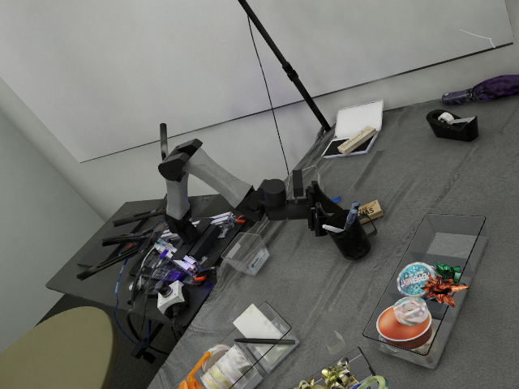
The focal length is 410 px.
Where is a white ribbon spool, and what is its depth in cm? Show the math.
Pixel: (224, 361)
Endpoints: (220, 359), (237, 379)
Size in the image = √((237 - 220)² + (379 - 359)²) = 26 px
Real size ≈ 5.8 cm
Depth = focal length × real size / size in the image = 410 × 5.8 / 26 = 91.5 cm
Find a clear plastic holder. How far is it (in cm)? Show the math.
Pixel: (245, 246)
Endpoints: (232, 240), (263, 264)
Size in the image = √((263 - 232)² + (264 - 240)²) = 39 px
Real size ≈ 12.1 cm
Depth = focal length × real size / size in the image = 410 × 12.1 / 39 = 127.2 cm
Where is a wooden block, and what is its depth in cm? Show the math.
Pixel: (358, 139)
Endpoints: (341, 152), (374, 128)
Size in the image = √((374 - 341)² + (152 - 128)²) = 41 px
Real size ≈ 13.9 cm
Depth = focal length × real size / size in the image = 410 × 13.9 / 41 = 139.0 cm
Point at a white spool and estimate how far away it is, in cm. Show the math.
Pixel: (237, 361)
Endpoints: (230, 349), (248, 369)
Size in the image = √((248 - 230)² + (369 - 349)²) = 27 px
Real size ≈ 5.8 cm
Depth = focal length × real size / size in the image = 410 × 5.8 / 27 = 88.1 cm
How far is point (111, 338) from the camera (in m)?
1.355
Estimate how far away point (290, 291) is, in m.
1.067
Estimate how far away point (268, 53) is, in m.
1.625
